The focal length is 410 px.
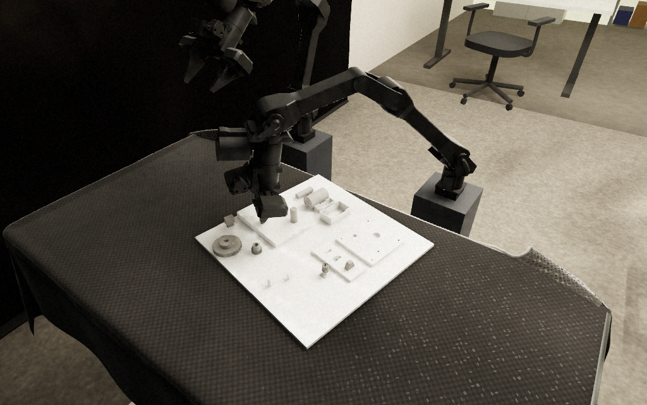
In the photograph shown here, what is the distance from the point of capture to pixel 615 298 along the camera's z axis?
1822mm

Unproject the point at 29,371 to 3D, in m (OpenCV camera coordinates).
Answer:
(-1.095, 0.629, 1.512)

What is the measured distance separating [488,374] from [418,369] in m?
0.116

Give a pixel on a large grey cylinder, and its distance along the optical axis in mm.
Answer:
(318, 199), 1001 mm

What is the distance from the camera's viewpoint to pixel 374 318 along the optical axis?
2.493 ft

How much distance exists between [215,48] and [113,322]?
614mm

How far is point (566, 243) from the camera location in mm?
2106

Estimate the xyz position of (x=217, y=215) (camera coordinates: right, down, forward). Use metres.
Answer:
(-0.261, 0.032, 0.996)

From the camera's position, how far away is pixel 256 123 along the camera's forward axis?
826 mm

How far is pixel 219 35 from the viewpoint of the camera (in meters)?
0.856

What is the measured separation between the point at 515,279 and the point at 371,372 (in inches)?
14.98

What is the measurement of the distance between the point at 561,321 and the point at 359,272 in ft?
1.269

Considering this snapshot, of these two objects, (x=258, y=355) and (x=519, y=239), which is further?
(x=519, y=239)

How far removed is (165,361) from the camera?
682 mm

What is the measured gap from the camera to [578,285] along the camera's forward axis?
0.823 metres

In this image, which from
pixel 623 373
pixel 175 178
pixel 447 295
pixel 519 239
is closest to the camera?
pixel 447 295

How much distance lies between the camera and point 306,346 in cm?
70.4

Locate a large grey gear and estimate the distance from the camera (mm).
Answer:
(223,247), 873 mm

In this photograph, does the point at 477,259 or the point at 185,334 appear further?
the point at 477,259
